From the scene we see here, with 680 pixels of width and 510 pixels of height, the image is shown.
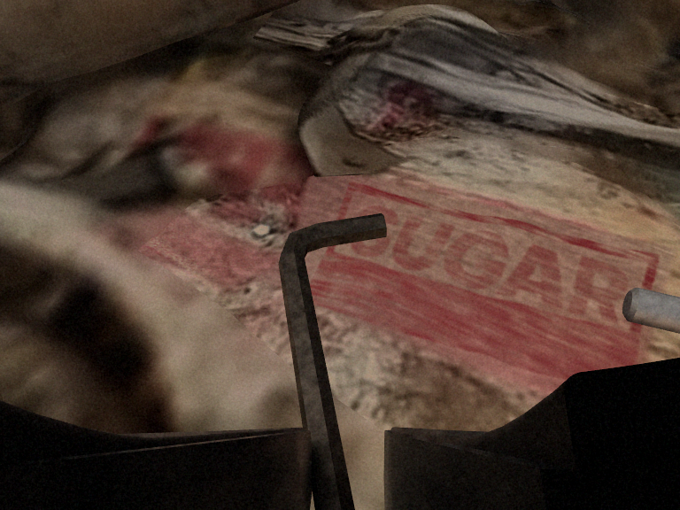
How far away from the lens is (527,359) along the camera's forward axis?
8.01 inches

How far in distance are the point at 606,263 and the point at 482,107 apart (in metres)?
0.146

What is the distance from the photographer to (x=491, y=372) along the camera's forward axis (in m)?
0.199

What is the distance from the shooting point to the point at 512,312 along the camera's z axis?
0.217 m

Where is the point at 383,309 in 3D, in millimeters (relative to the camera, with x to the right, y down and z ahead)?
(18, 23, 214)

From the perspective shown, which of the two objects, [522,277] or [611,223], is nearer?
[522,277]

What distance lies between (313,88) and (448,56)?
95 millimetres

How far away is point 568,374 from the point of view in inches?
7.90

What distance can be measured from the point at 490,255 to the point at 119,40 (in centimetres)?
26.0

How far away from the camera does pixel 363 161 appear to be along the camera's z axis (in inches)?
10.93

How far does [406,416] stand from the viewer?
0.186 meters

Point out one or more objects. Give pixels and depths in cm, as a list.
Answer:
- dirty woven fabric [409, 52]: 32.8 cm
- dark grey hex key [305, 353]: 10.3 cm

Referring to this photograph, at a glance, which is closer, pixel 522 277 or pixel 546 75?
pixel 522 277

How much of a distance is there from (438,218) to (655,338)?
0.107 metres

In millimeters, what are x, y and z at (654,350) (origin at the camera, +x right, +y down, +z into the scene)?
(130, 39, 206)

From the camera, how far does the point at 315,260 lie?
0.249 meters

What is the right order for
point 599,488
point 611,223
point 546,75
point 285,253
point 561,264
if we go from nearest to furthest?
point 599,488, point 285,253, point 561,264, point 611,223, point 546,75

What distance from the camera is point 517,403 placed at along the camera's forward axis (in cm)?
19.3
